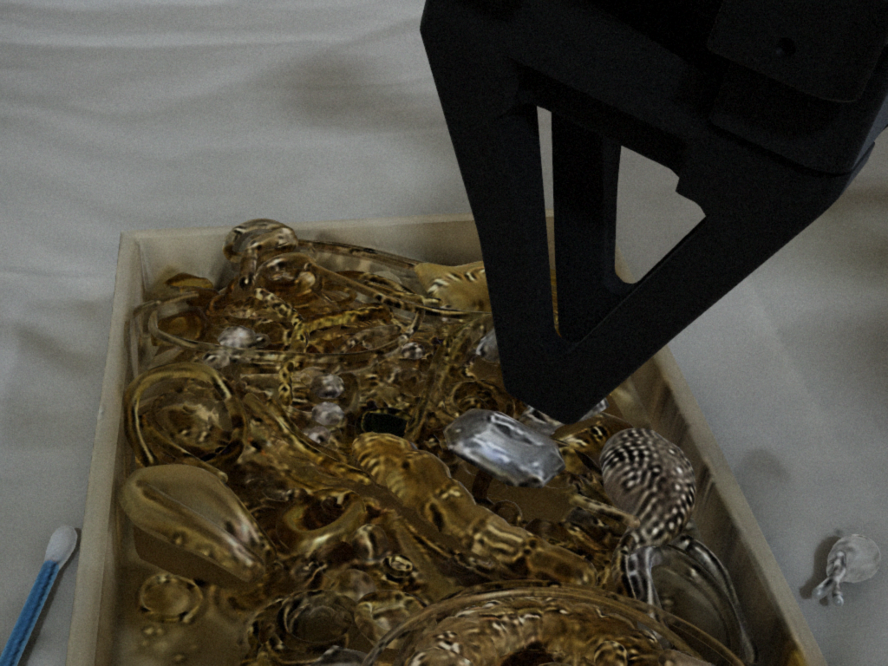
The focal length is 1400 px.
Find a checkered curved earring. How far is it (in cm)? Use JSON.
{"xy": [630, 455], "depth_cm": 27.1}
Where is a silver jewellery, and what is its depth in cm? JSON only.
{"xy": [849, 557], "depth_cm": 26.7}
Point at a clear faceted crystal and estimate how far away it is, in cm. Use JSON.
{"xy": [502, 453], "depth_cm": 27.8}
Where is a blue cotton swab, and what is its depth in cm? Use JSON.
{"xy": [33, 603], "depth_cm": 25.8}
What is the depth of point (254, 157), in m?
0.437
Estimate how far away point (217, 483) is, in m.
0.269
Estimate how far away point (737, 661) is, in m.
0.234
